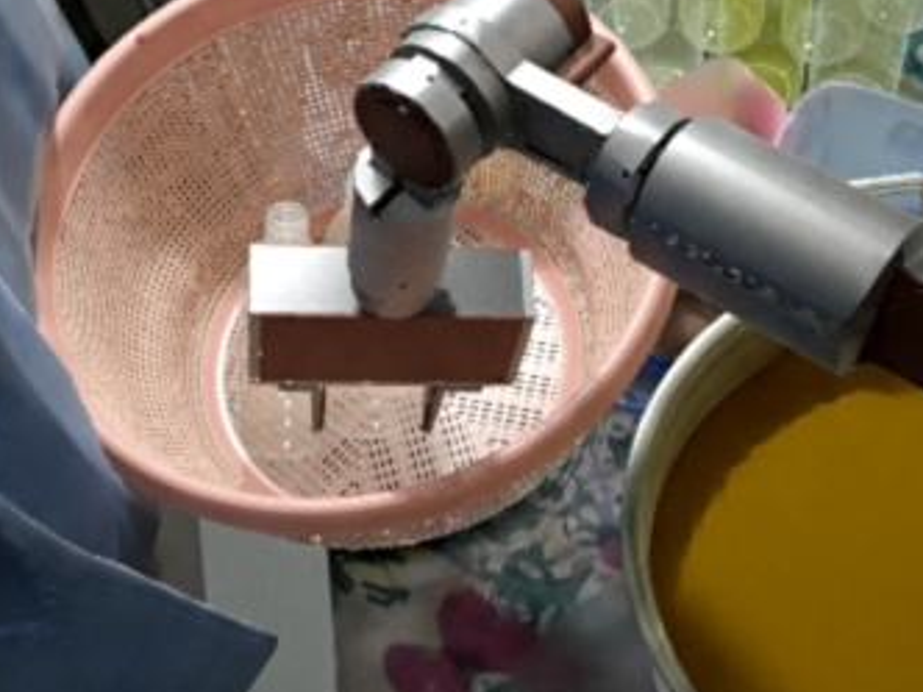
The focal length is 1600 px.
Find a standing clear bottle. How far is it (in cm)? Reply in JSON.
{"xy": [885, 4], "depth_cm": 105.0}
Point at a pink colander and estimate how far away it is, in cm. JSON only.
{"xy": [532, 465], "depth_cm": 85.3}
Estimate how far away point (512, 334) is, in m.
0.866
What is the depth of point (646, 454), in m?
0.867
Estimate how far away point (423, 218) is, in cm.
75.6
